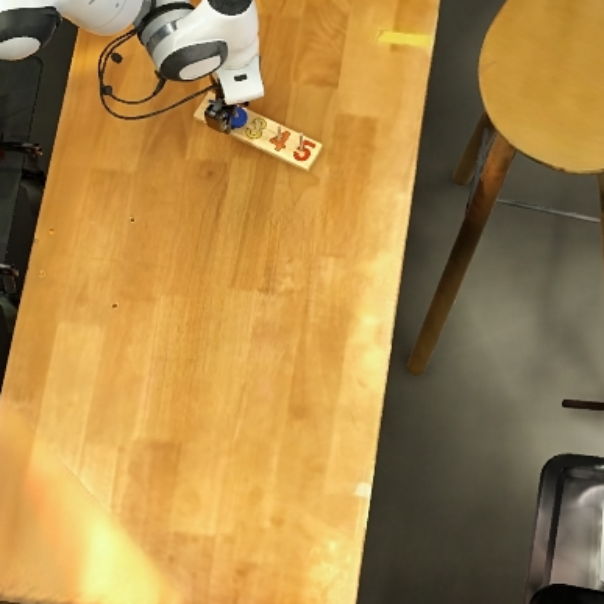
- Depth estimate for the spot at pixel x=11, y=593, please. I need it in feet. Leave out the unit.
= 13.6
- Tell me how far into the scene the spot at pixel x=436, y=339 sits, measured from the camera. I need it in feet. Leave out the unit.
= 16.6
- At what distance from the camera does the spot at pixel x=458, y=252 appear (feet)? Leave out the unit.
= 15.9
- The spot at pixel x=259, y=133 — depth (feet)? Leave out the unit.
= 14.8
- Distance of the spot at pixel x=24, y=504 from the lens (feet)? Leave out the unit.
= 13.8
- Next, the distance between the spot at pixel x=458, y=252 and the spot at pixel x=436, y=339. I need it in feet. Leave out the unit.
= 0.9
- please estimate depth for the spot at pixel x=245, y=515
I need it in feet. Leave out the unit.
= 13.8
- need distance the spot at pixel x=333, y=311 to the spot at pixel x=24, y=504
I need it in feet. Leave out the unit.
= 1.9
